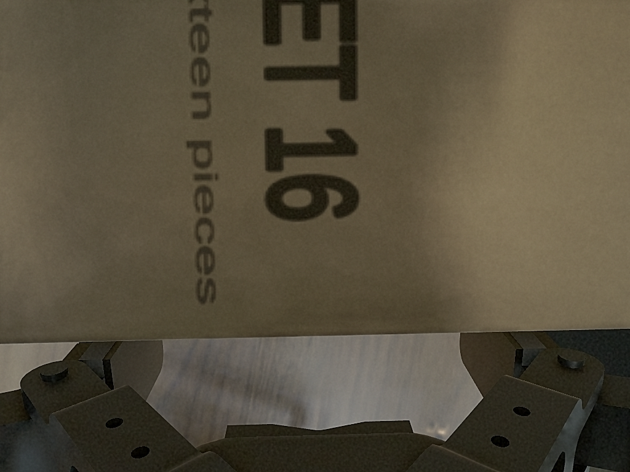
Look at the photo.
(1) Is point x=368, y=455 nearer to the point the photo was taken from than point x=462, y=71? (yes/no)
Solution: Yes
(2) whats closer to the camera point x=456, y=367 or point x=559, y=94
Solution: point x=559, y=94
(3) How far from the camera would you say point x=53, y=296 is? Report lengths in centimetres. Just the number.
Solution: 10.3
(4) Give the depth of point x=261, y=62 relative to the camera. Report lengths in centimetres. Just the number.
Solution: 10.1
